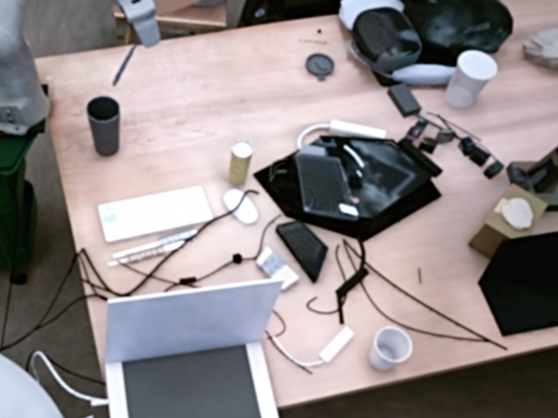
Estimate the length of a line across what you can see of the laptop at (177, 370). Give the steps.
Actual size ≈ 36.1 cm
Edges: (106, 380), (265, 359)
Size in pixels = sqrt((265 - 106)^2 + (380 - 359)^2) = 160 px
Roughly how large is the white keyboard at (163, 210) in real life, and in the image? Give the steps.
Actual size ≈ 27.7 cm
Edges: (102, 224), (206, 202)
Size in pixels = sqrt((206 - 102)^2 + (224 - 202)^2) = 106 px
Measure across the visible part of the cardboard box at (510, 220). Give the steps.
Actual size ≈ 19.0 cm
Edges: (486, 256), (529, 193)
Size in pixels = sqrt((529 - 486)^2 + (256 - 193)^2) = 76 px
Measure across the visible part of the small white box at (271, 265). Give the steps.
Actual size ≈ 10.8 cm
Edges: (260, 254), (290, 285)
Size in pixels = sqrt((290 - 260)^2 + (285 - 254)^2) = 43 px
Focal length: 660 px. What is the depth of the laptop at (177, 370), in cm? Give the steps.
Distance from the camera = focal length * actual size / size in pixels = 660 * 36.1 / 160 = 148.9 cm
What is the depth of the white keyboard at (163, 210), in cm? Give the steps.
Distance from the camera = focal length * actual size / size in pixels = 660 * 27.7 / 106 = 172.5 cm
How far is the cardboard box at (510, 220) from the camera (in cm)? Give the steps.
Distance from the camera = focal length * actual size / size in pixels = 660 * 19.0 / 76 = 165.0 cm
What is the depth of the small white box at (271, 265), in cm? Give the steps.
Distance from the camera = focal length * actual size / size in pixels = 660 * 10.8 / 43 = 165.8 cm
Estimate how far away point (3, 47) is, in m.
1.481
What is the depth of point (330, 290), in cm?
163.2
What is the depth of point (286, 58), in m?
2.012
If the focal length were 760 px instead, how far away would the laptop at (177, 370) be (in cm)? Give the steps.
Distance from the camera = focal length * actual size / size in pixels = 760 * 36.1 / 160 = 171.5 cm
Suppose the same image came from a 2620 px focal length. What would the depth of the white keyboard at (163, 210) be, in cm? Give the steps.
Distance from the camera = focal length * actual size / size in pixels = 2620 * 27.7 / 106 = 684.7 cm
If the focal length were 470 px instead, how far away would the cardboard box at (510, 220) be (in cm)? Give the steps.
Distance from the camera = focal length * actual size / size in pixels = 470 * 19.0 / 76 = 117.5 cm
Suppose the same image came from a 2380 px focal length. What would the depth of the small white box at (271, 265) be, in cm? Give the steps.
Distance from the camera = focal length * actual size / size in pixels = 2380 * 10.8 / 43 = 597.8 cm
